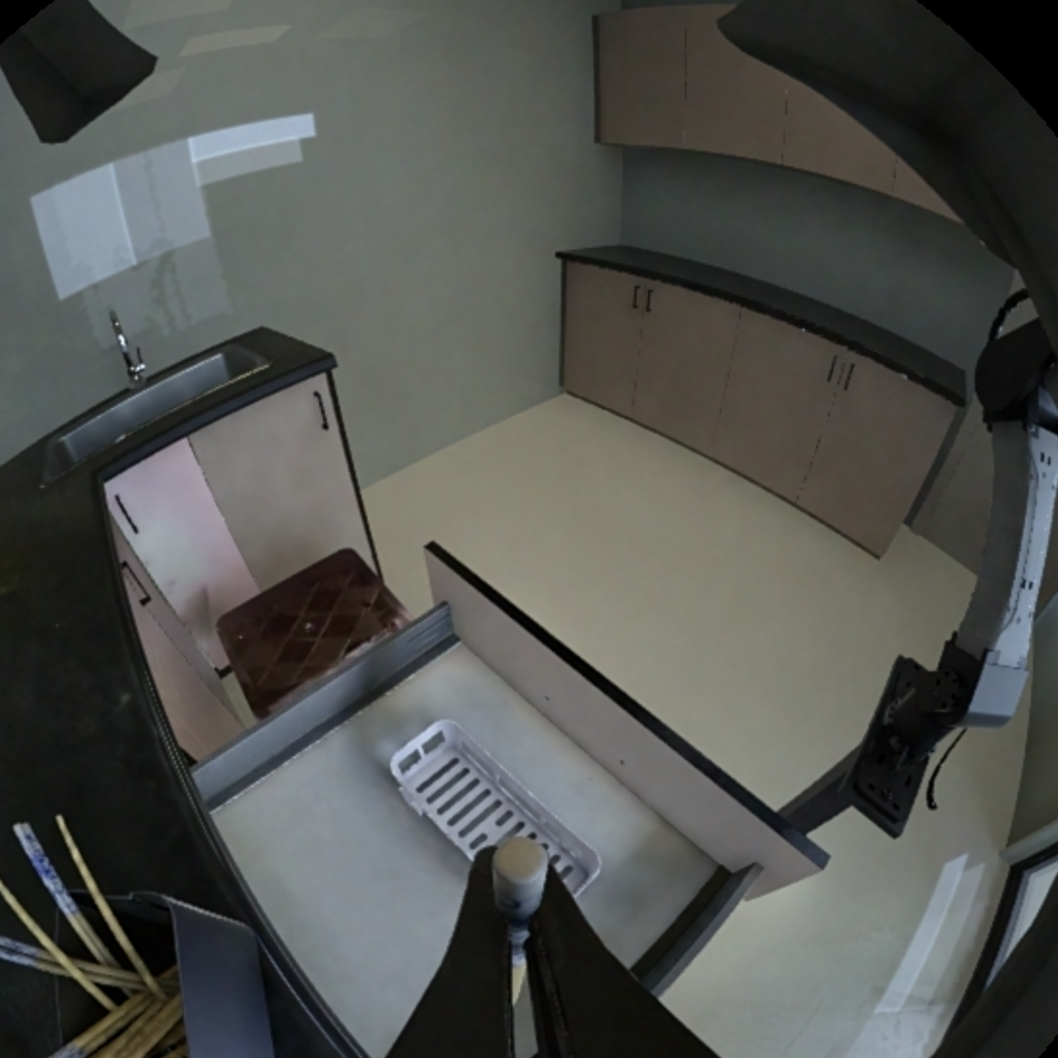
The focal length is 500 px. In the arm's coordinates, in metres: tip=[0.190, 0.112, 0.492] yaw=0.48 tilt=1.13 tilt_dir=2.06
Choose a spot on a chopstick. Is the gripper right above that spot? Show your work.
Chopstick: pixel (126, 1016)
Where the gripper would land: (511, 943)
Offset right in the picture ≈ -0.265 m
Offset up in the picture ≈ -0.092 m
Picture right, in the arm's axes = (cos(yaw), sin(yaw)) = (cos(0.48), sin(0.48)) = (0.887, 0.462)
Picture up, in the arm's axes = (-sin(yaw), cos(yaw)) = (-0.462, 0.887)
Move = offset right · picture right + offset up · picture up = -0.265 · (0.887, 0.462) + (-0.092) · (-0.462, 0.887) = (-0.193, -0.204) m
Goal = tip + move = (0.190, 0.112) + (-0.193, -0.204) = (-0.003, -0.092) m
Length of the move = √((-0.193)² + (-0.204)²) = 0.281 m
Lined up (within 0.02 m)? 0.281 ≥ 0.02, so no
